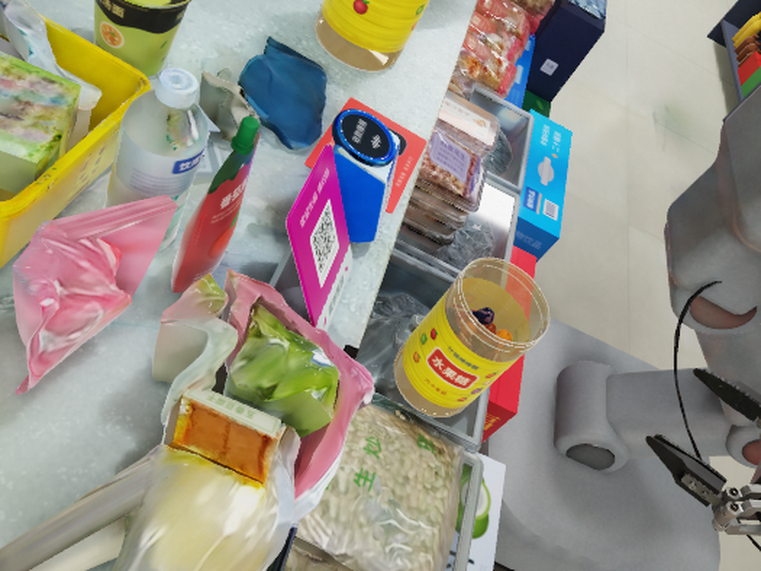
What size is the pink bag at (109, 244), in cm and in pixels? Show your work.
Real size ≈ 14.1 cm
Endpoints: (17, 321), (167, 197)
Size in the image = √((167 - 17)² + (321 - 197)²) = 195 px
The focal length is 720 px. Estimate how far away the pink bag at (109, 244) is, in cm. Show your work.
Distance from the camera = focal length · real size / size in the image = 720 · 14.1 / 195 = 52.1 cm
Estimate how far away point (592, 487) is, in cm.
149.1
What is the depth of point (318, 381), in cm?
58.7
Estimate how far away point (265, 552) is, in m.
0.523
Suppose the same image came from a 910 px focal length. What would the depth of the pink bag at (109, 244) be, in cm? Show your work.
Distance from the camera = focal length · real size / size in the image = 910 · 14.1 / 195 = 65.8 cm
